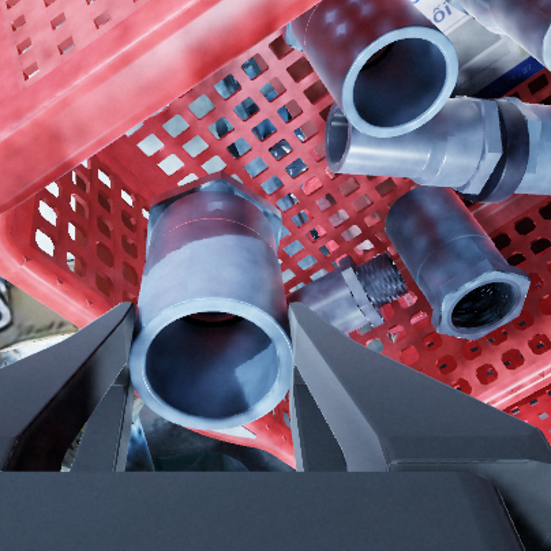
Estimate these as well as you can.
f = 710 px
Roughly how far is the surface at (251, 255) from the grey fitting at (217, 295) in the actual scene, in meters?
approximately 0.021 m
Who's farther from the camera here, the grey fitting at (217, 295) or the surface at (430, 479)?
the grey fitting at (217, 295)
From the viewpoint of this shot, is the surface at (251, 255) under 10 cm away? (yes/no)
no
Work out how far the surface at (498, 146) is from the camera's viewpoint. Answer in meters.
approximately 0.251 m
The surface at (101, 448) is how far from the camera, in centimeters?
approximately 13.2 cm
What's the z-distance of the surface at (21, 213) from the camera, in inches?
approximately 7.2 in
